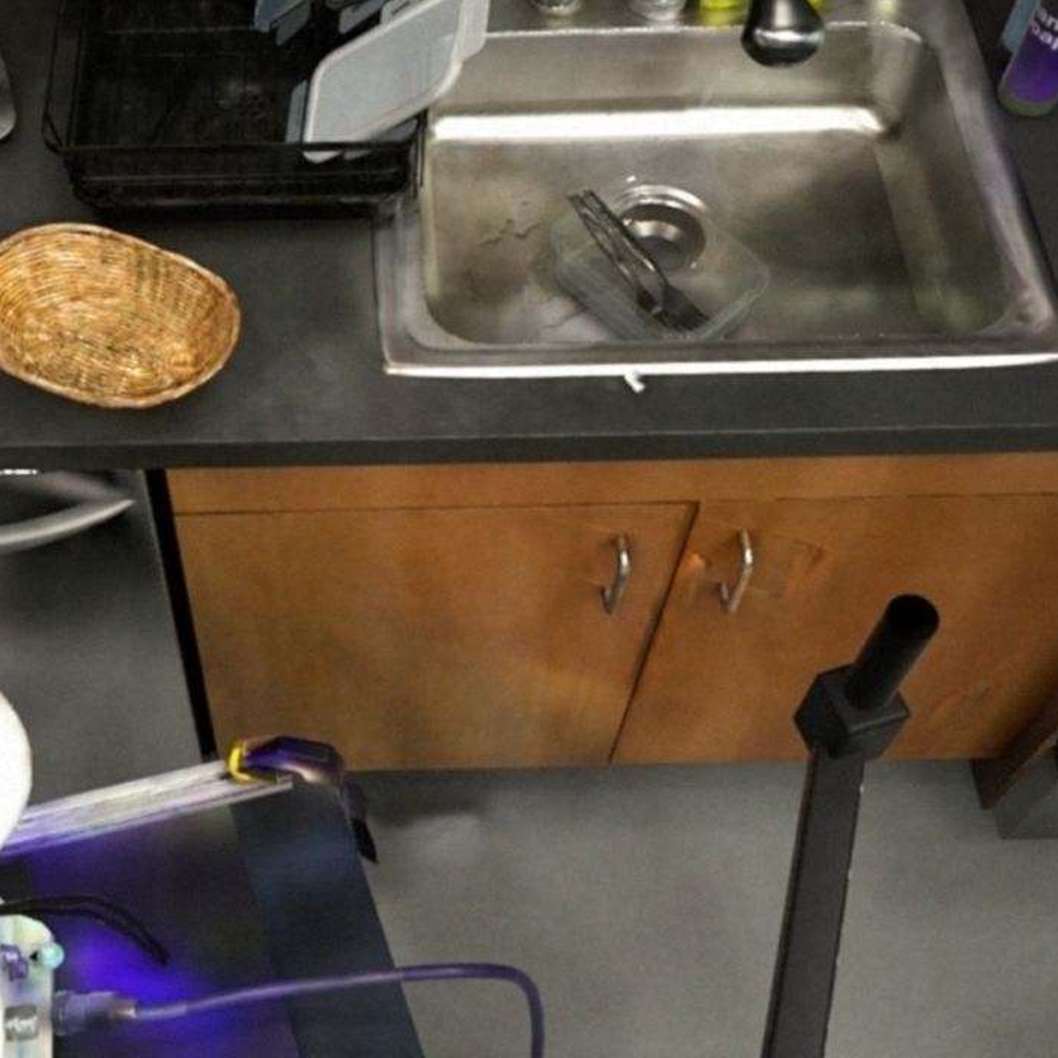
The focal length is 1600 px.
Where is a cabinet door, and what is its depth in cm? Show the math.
Position in the image: (494, 604)
Endpoints: (197, 643), (651, 632)
Size in pixels = √((651 - 197)² + (643 - 632)²) = 454 px
Physical size ≈ 45.3 cm
Depth = focal length · physical size / size in pixels = 1600 · 45.3 / 454 = 159.6 cm
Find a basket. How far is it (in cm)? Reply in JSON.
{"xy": [212, 354], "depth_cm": 126.2}
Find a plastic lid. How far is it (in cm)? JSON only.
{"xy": [434, 50], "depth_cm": 124.8}
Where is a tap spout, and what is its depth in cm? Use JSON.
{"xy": [787, 39], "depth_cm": 123.1}
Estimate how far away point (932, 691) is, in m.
1.72
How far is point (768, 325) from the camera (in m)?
1.46
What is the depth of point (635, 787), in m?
2.00
